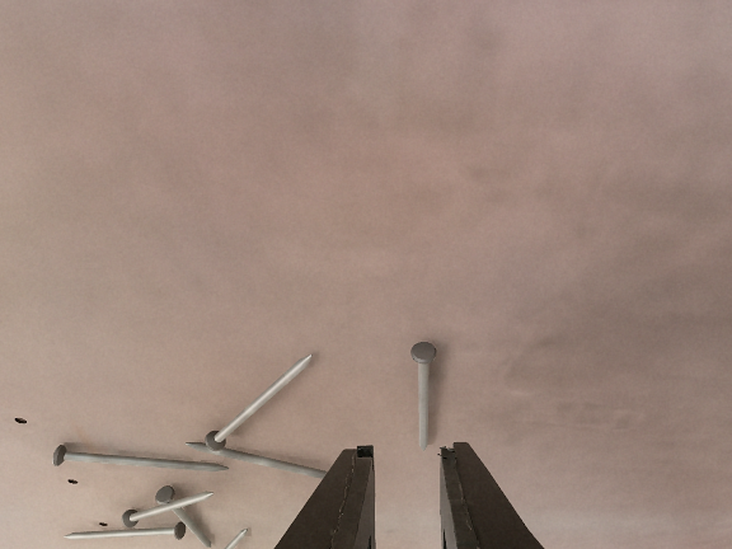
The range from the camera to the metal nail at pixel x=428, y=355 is 10.0 cm.
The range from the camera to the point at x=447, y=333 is 10.0 cm.
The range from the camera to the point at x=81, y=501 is 15.6 cm.
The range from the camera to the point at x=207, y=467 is 13.6 cm.
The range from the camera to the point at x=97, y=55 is 7.0 cm.
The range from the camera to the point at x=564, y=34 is 6.3 cm.
